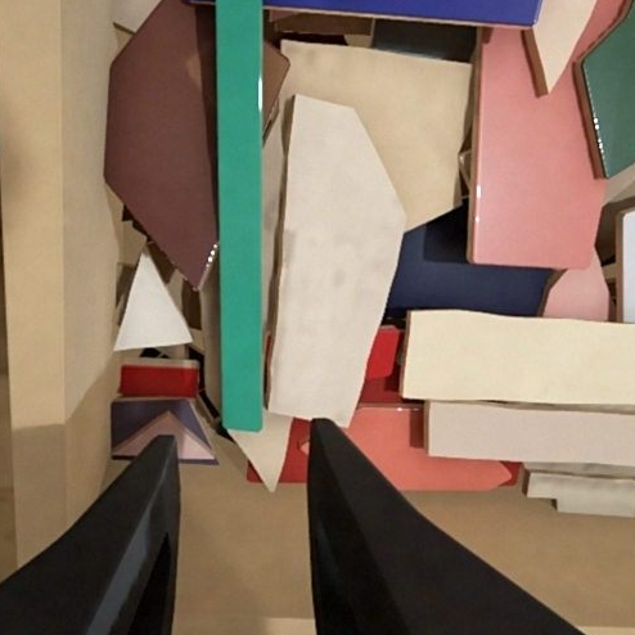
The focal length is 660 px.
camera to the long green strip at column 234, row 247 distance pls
Seen from the camera, the long green strip at column 234, row 247 lies at a depth of 13.6 cm.

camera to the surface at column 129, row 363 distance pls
Seen from the camera, the surface at column 129, row 363 lies at a depth of 16.0 cm.

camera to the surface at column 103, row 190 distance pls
Seen from the camera, the surface at column 103, row 190 lies at a depth of 13.7 cm.

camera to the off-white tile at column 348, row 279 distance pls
Seen from the camera, the off-white tile at column 348, row 279 lies at a depth of 15.2 cm.

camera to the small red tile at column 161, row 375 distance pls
Seen from the camera, the small red tile at column 161, row 375 lies at a depth of 16.3 cm.

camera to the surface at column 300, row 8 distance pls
Seen from the camera, the surface at column 300, row 8 lies at a depth of 13.4 cm.

